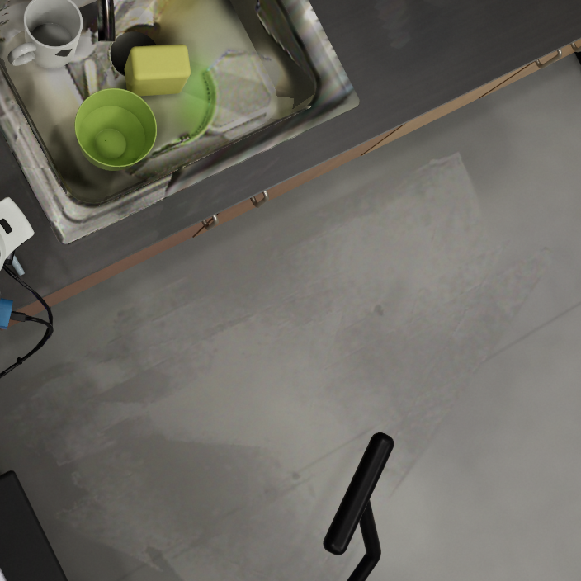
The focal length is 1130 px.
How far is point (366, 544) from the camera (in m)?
1.615
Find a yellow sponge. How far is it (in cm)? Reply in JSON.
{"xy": [157, 68], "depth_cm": 195.5}
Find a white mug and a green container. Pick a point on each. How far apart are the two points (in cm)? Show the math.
White mug: pixel (63, 26), depth ~ 202.7 cm
Green container: pixel (128, 133), depth ~ 203.5 cm
Gap in the image plane ~ 22.1 cm
Depth gap = 203.5 - 202.7 = 0.8 cm
Total distance = sqrt(gap in the image plane**2 + depth gap**2) = sqrt(22.1**2 + 0.8**2) = 22.1 cm
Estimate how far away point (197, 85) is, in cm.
210.2
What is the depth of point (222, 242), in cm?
279.4
